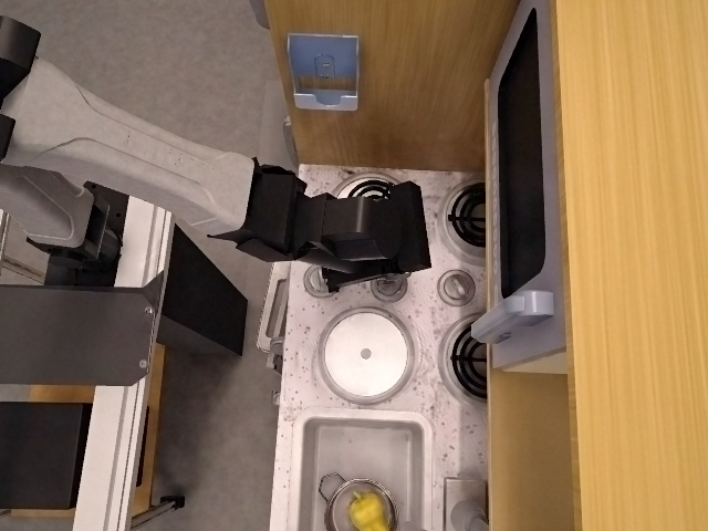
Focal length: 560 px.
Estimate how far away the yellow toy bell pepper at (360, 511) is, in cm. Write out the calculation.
Physical size: about 4.4 cm
Endpoints: (349, 511), (382, 511)
Apparent size = 382 - 349 = 33 px
Distance = focal length * physical size / apparent size = 560 * 4.4 / 33 = 74.7 cm
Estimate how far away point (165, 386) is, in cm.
136.8
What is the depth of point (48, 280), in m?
0.755
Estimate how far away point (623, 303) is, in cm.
33.7
